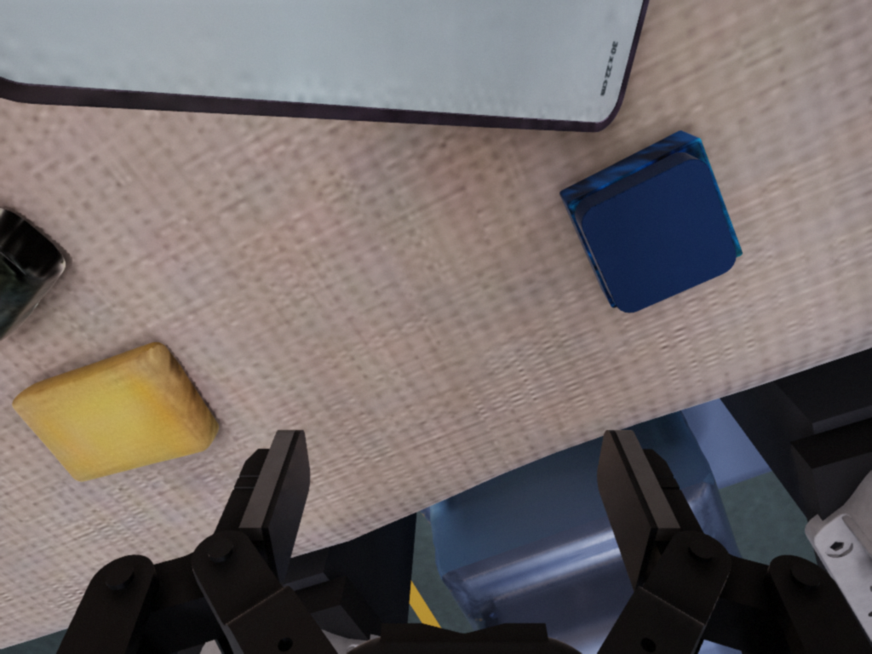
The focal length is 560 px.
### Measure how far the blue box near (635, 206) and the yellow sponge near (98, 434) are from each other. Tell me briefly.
About 33.5 centimetres apart.

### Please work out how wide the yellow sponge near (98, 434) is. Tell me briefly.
10.2 centimetres, roughly.

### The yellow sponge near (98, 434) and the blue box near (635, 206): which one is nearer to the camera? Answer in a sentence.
The blue box is the nearer one.

